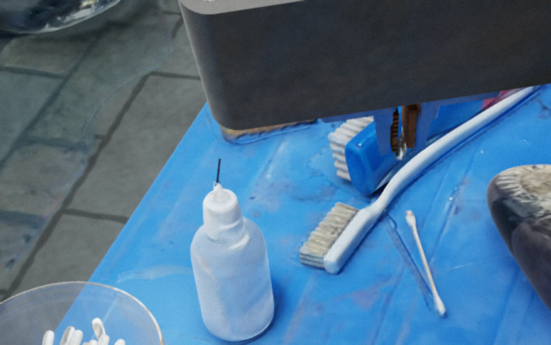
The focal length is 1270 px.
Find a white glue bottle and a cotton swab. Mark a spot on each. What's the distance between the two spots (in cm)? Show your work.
White glue bottle: at (221, 270), depth: about 55.6 cm
Cotton swab: at (438, 300), depth: about 58.8 cm
Difference across the image: about 10.0 cm
Depth difference = 58.8 - 55.6 = 3.2 cm
Distance = sqrt(difference across the image^2 + depth difference^2) = sqrt(10.0^2 + 3.2^2) = 10.5 cm
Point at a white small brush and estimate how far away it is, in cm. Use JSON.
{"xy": [328, 251], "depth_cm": 61.3}
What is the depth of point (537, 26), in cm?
38.6
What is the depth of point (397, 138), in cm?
49.3
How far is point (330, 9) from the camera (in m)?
0.359
